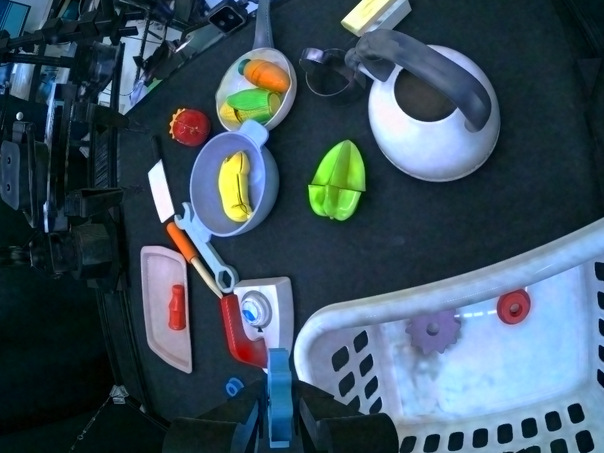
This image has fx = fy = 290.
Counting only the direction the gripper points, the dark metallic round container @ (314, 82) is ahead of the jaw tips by 127 millimetres.
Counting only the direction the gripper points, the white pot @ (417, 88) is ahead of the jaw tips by 78 millimetres.
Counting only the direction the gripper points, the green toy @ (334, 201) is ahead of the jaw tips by 108 millimetres.
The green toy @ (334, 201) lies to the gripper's right.
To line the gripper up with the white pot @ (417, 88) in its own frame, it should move 140 millimetres to the right and 226 millimetres up.
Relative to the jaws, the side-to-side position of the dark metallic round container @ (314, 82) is 45 millimetres to the right.
